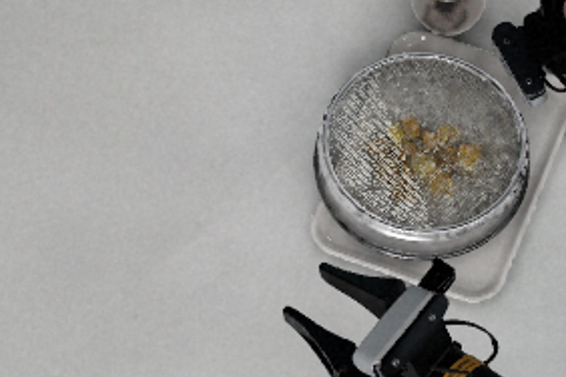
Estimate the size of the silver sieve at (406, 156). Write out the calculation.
Physical span ≈ 20.4 cm
Edges: (313, 156), (529, 156)
Span in pixels = 529 - 313 = 216 px
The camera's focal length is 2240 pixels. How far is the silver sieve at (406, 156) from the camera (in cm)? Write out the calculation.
Distance from the camera = focal length · physical span / span in pixels = 2240 · 20.4 / 216 = 211.6 cm
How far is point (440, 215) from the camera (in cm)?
209.0
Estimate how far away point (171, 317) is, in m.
2.092
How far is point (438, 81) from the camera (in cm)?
221.3
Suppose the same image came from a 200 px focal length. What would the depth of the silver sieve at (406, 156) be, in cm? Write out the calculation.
Distance from the camera = focal length · physical span / span in pixels = 200 · 20.4 / 216 = 18.9 cm
